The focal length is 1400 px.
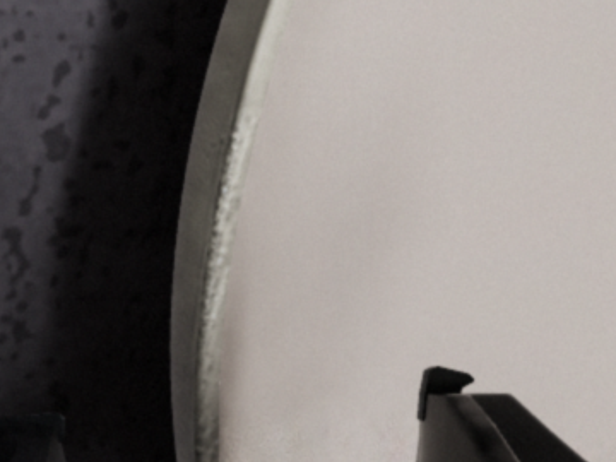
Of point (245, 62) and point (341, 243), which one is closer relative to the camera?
point (245, 62)

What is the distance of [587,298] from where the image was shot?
210 mm

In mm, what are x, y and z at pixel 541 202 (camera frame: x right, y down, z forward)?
(32, -4, 195)

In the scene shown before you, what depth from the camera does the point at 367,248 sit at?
175mm

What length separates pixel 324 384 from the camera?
17.7cm

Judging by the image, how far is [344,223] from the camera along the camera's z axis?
171mm

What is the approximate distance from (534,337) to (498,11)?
0.052 m

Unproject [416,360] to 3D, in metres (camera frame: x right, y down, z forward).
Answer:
(0.014, 0.017, 0.188)

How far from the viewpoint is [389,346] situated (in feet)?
0.602

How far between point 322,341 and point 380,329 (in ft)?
0.034

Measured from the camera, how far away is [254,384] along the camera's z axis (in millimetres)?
165

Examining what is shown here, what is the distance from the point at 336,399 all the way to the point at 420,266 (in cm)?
2.0

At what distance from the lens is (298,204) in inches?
6.45

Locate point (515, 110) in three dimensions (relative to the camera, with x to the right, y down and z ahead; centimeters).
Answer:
(2.7, -1.6, 18.5)

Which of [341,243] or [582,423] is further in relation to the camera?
[582,423]

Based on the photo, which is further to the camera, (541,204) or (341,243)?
(541,204)

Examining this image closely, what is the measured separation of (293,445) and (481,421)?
0.237 ft

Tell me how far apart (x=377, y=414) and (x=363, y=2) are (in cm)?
5.7

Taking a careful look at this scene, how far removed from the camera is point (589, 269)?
208 mm

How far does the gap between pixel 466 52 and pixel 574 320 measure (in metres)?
0.053

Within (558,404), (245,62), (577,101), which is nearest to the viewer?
(245,62)

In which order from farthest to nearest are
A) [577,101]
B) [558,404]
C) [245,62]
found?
1. [558,404]
2. [577,101]
3. [245,62]

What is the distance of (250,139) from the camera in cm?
12.2
